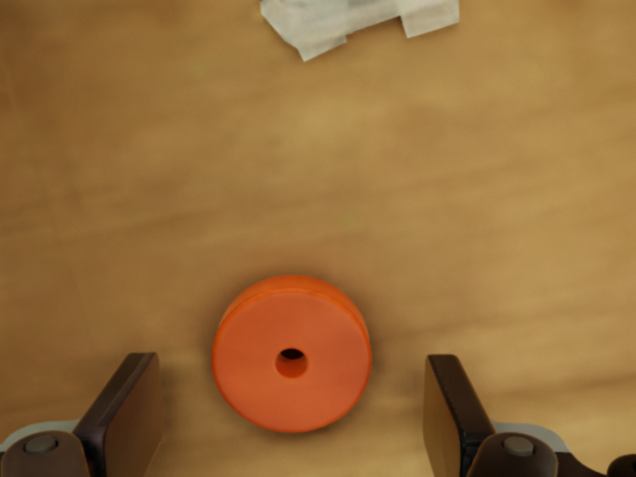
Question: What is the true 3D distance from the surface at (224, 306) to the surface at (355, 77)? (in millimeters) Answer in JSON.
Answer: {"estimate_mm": 62}

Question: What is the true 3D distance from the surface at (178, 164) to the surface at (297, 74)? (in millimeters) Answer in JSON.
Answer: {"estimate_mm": 34}

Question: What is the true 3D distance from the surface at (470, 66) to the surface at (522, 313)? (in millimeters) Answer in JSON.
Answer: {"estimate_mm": 60}

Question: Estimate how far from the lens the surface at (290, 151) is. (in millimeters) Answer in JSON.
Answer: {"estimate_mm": 145}

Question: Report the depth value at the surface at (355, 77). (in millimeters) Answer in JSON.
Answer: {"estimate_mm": 140}

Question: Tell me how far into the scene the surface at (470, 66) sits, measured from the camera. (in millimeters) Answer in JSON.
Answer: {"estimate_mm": 140}

